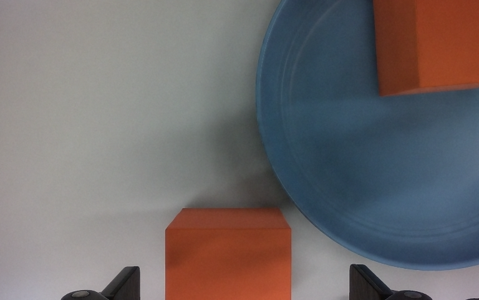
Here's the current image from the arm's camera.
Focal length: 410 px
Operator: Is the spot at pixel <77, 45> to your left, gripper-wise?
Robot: yes
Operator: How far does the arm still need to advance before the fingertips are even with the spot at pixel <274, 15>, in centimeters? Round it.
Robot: around 5 cm
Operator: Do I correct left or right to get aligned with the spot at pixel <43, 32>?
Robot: left
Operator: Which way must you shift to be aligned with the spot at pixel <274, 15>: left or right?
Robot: right
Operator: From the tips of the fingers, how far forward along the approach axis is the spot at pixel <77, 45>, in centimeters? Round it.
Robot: around 8 cm
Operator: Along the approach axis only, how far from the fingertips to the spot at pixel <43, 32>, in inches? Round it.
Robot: around 3 in
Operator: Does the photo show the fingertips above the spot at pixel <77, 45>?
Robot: no
